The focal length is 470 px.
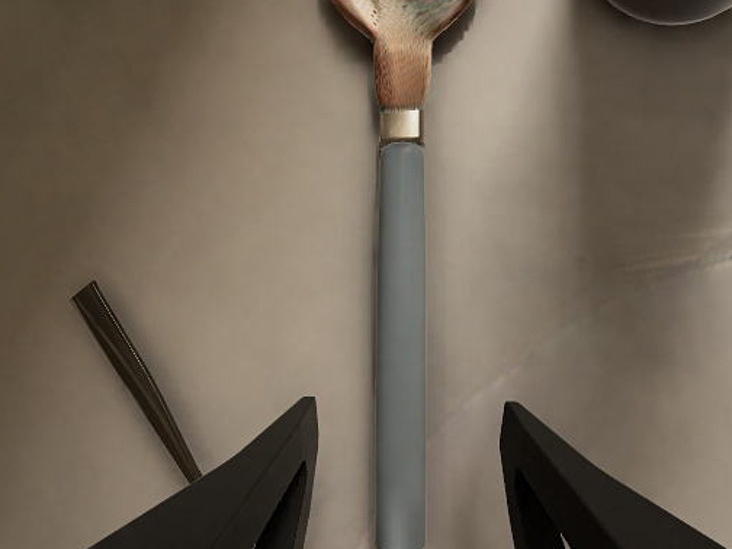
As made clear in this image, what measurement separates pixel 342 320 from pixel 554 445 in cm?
8.4

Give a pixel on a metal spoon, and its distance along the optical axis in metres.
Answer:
(103, 320), 0.155 metres

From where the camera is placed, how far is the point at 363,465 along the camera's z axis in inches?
6.02

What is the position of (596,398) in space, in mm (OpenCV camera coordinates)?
(74, 40, 148)

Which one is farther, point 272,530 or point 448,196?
point 448,196

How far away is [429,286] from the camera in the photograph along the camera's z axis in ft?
0.499

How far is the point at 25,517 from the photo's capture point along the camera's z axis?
16.1 centimetres

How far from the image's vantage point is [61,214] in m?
0.162

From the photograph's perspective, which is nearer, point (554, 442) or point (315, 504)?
point (554, 442)

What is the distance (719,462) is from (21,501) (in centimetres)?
23.0

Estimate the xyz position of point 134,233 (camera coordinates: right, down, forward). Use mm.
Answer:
(-77, -14, 160)

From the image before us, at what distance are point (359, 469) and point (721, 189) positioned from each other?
14.6 cm

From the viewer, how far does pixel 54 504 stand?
0.527 ft

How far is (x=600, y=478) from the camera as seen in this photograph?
2.80 inches

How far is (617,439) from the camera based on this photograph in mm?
147

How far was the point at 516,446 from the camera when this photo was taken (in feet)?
0.317

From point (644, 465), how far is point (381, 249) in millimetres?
109

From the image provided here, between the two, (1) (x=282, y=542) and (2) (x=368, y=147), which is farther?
(2) (x=368, y=147)
